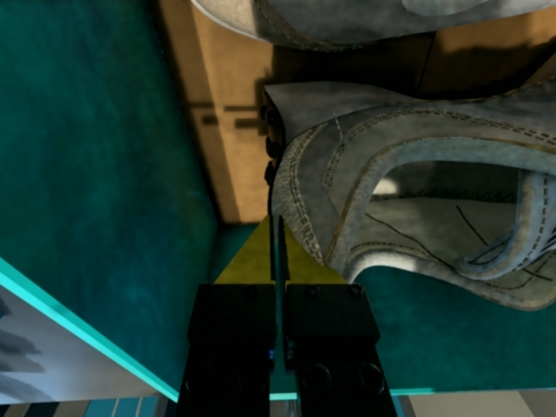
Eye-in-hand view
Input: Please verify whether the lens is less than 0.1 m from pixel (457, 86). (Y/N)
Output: N
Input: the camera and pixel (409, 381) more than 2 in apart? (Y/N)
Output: Y
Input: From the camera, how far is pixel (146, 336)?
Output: 102 mm
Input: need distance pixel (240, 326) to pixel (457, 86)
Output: 193 mm
